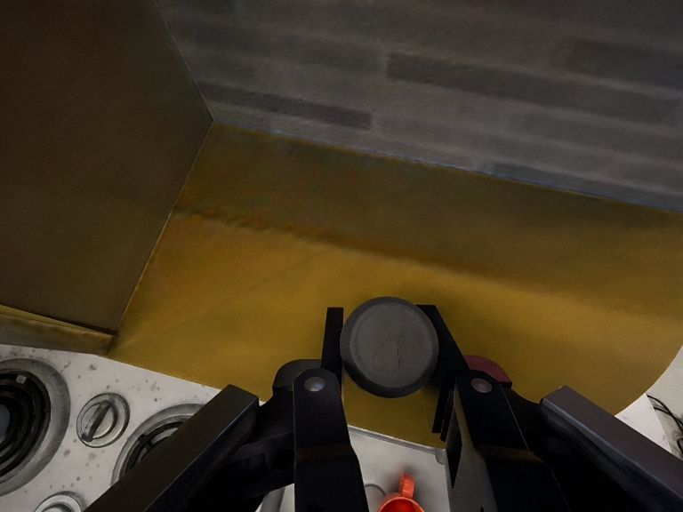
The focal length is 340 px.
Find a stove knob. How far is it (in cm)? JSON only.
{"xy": [95, 422], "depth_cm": 35.0}
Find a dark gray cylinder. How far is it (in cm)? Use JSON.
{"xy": [385, 327], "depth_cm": 9.3}
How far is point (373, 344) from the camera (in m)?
0.092
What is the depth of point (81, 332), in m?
0.135
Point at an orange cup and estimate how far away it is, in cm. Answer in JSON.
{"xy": [405, 484], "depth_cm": 37.0}
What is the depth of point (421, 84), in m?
0.142
